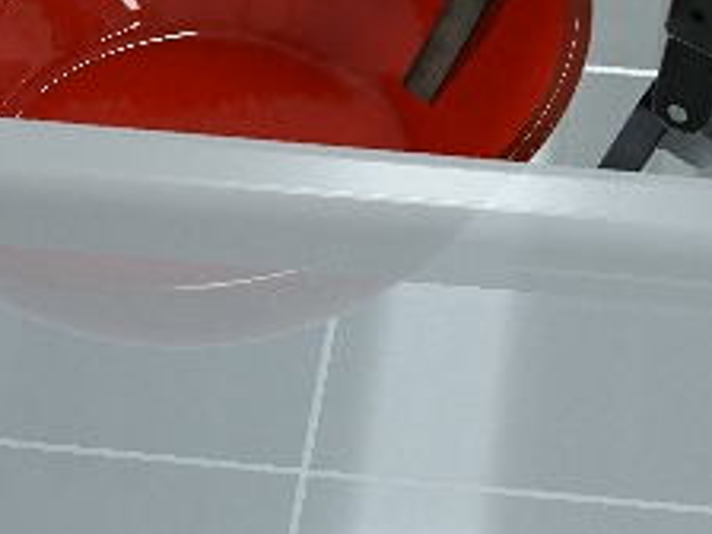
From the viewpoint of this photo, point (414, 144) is 98.3 centimetres away.
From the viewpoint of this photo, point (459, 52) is 90.2 centimetres away.
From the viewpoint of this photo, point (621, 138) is 89.4 centimetres away.
